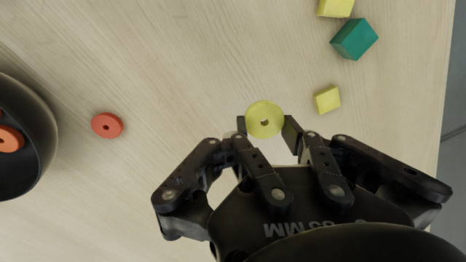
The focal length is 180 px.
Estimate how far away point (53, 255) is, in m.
0.38
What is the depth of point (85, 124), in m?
0.24
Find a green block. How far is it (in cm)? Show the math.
Location: (344, 43)
Opposite edges: (342, 26), (366, 50)
Size in pixels = sqrt((366 - 342)**2 + (50 - 26)**2) = 34 px
True size ~ 4.1 cm
Depth = focal length * true size / size in pixels = 180 * 4.1 / 34 = 21.7 cm
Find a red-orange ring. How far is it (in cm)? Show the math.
Location: (112, 129)
Opposite edges: (97, 135), (117, 115)
Size in pixels = sqrt((117 - 97)**2 + (135 - 115)**2) = 28 px
True size ~ 3.9 cm
Depth = focal length * true size / size in pixels = 180 * 3.9 / 28 = 25.1 cm
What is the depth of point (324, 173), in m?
0.08
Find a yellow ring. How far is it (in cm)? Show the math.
Location: (274, 114)
Opposite edges: (261, 99), (267, 138)
Size in pixels = sqrt((267 - 261)**2 + (138 - 99)**2) = 39 px
True size ~ 3.7 cm
Depth = focal length * true size / size in pixels = 180 * 3.7 / 39 = 17.1 cm
